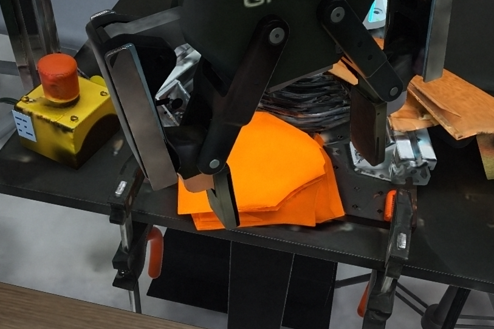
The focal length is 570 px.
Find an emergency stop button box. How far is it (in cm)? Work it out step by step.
Location: (63, 122)
Endpoints: (32, 150), (91, 81)
Apparent size = √((91 − 32)² + (150 − 81)²) = 91 px
Physical size ≈ 9.6 cm
Distance from the camera = focal length × physical size / apparent size = 570 × 9.6 / 91 = 60.1 cm
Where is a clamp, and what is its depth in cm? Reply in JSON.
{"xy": [138, 235], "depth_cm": 59.3}
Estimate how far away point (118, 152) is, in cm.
61.6
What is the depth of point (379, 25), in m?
0.73
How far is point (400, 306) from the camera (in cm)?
133.3
